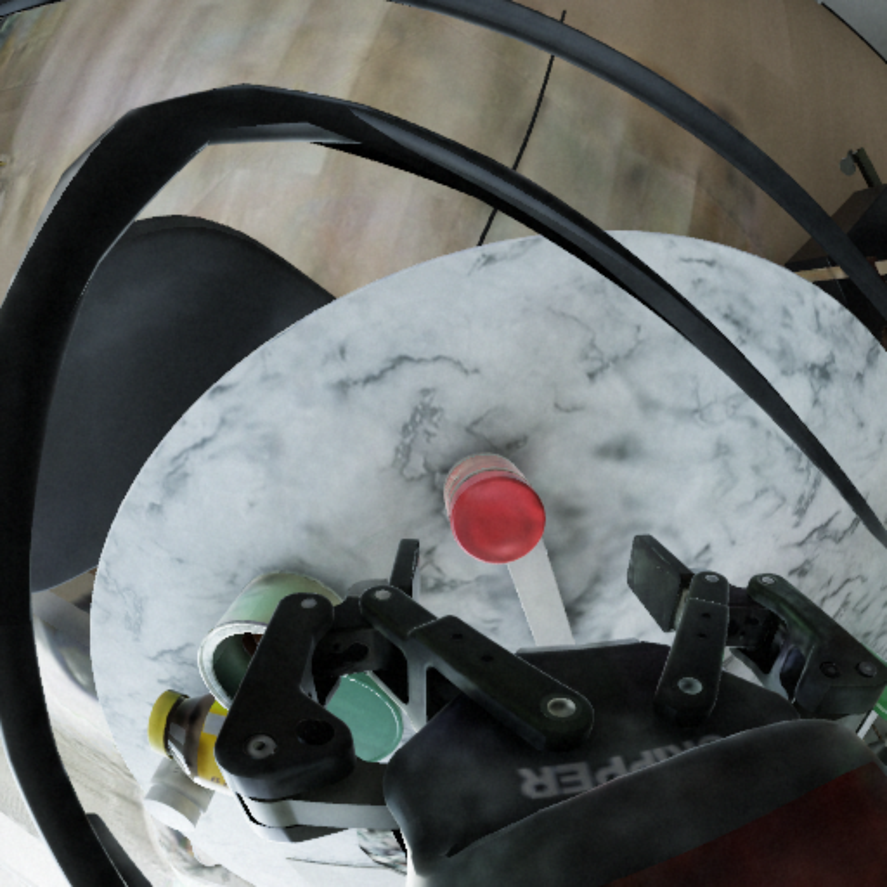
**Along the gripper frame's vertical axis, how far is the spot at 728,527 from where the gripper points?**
3.6 centimeters down.

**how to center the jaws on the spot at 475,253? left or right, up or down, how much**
1.3 centimeters to the left and 12.9 centimeters up.

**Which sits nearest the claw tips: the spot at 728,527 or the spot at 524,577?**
The spot at 524,577.

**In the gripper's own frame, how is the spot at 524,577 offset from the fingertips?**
1.6 centimeters to the right, 5.0 centimeters down and 6.7 centimeters forward.

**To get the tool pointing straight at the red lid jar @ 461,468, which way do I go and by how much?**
2.1 centimeters to the left and 1.5 centimeters up.

